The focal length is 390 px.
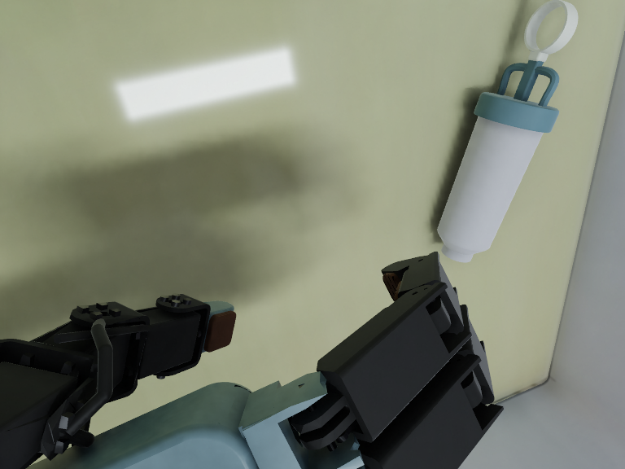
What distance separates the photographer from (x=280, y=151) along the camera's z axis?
0.272m

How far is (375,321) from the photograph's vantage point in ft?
0.408

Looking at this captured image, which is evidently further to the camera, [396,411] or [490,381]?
[490,381]

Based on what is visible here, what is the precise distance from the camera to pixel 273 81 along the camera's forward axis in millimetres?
250

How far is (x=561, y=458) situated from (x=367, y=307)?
0.309 m

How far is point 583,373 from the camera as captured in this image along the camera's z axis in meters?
0.480

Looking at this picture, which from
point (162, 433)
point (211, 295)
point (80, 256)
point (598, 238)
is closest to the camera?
point (162, 433)

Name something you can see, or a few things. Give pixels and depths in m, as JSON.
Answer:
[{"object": "white cylinder", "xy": [472, 220], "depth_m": 0.303}]

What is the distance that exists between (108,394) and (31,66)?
19.2 cm

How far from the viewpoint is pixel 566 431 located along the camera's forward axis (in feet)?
1.548

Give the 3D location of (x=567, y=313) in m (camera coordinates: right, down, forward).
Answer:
(0.307, 0.095, 0.468)

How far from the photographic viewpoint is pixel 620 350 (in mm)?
444

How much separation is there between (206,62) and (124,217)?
0.114 meters

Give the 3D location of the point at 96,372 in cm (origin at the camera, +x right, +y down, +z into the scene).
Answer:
(-6.5, 4.1, 11.6)

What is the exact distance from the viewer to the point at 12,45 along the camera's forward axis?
0.202m

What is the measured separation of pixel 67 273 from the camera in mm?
263

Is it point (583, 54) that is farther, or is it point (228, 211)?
point (583, 54)

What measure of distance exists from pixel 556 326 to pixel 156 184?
1.598ft
